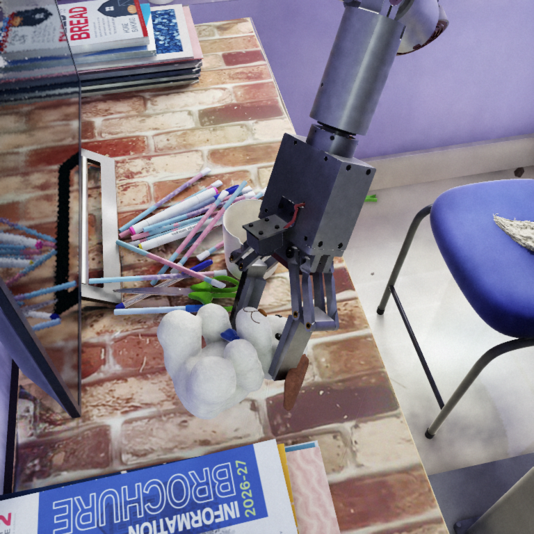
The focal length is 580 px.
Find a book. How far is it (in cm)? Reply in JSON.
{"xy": [149, 67], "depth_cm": 105.9}
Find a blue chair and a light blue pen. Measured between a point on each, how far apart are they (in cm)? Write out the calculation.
Blue chair: pixel (499, 298), depth: about 113.9 cm
Light blue pen: pixel (192, 307), depth: about 76.3 cm
Difference across the image: about 55.4 cm
Depth difference = 113.9 - 76.3 = 37.6 cm
Total distance = sqrt(difference across the image^2 + depth difference^2) = sqrt(55.4^2 + 37.6^2) = 67.0 cm
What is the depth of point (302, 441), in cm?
66.2
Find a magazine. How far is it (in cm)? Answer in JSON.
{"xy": [173, 42], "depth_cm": 108.8}
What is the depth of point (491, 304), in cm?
114.2
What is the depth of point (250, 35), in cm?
120.5
